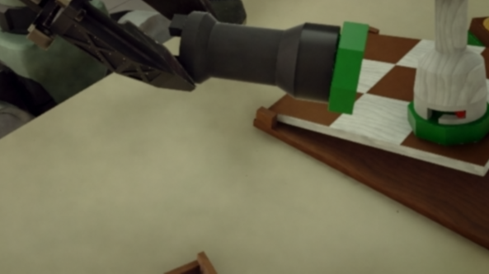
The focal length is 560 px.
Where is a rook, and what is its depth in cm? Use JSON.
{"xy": [275, 52], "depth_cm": 28.0}
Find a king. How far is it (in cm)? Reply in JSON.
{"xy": [447, 89], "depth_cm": 31.8}
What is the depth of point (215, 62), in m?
0.290
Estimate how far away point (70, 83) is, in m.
0.628
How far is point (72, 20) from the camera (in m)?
0.260
